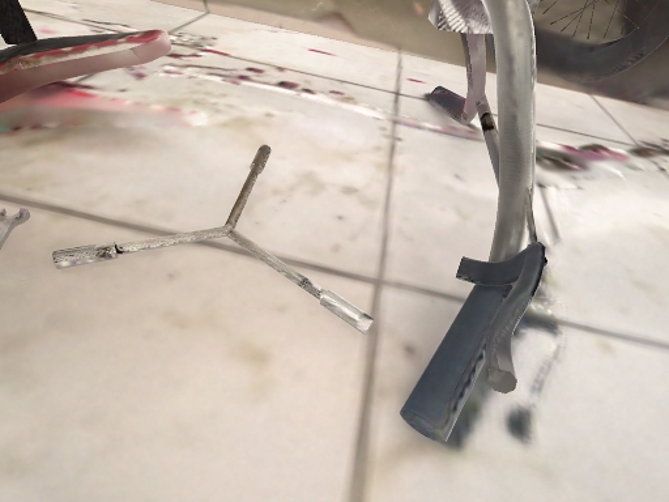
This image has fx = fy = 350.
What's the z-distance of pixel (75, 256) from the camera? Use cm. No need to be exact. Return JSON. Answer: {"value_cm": 26}
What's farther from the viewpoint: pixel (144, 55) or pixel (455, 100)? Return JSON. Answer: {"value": "pixel (455, 100)"}
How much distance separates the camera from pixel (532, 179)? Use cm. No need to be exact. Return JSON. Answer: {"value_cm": 27}
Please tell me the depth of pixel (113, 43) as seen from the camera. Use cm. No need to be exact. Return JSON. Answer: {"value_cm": 34}
